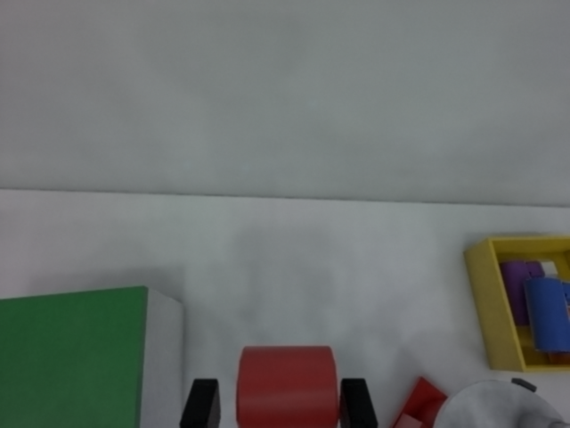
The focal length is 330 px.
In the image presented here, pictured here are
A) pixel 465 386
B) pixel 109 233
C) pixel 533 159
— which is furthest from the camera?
pixel 109 233

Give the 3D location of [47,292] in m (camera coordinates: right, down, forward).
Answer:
(-0.273, 0.090, 0.384)

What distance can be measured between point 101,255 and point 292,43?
330 mm

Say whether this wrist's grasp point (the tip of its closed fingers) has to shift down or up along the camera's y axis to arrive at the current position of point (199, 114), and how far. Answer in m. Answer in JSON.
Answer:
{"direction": "up", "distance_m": 0.154}

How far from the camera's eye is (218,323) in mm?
370

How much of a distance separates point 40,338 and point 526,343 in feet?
1.51

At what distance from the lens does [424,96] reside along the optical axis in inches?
10.39

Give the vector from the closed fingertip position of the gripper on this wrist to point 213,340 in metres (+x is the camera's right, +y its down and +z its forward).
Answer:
(-0.076, 0.071, 0.243)

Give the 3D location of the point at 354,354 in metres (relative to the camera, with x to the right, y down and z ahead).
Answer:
(0.075, 0.150, 0.357)

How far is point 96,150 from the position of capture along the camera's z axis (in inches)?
13.96

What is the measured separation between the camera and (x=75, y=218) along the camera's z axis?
419mm

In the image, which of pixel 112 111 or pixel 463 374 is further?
pixel 463 374

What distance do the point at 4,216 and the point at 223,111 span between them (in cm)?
34.0

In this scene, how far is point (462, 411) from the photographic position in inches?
9.44

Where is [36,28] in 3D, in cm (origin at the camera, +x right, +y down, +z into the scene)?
(-16.3, -12.2, 22.0)

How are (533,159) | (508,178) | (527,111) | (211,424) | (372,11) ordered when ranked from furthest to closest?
(508,178) → (533,159) → (527,111) → (372,11) → (211,424)

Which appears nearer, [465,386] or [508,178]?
[465,386]

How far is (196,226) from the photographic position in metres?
0.41

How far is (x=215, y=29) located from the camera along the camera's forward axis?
216 mm

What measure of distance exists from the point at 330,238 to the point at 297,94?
0.19m

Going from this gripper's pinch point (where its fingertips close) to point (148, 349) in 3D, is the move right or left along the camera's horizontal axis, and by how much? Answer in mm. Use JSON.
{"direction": "left", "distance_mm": 109}

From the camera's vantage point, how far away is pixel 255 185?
0.42 m

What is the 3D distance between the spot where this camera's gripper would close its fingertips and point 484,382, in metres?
0.20

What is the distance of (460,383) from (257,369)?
33.1 cm

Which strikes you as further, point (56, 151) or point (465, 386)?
point (56, 151)

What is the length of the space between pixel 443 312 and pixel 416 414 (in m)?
0.11

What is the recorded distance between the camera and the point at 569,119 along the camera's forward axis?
28.2cm
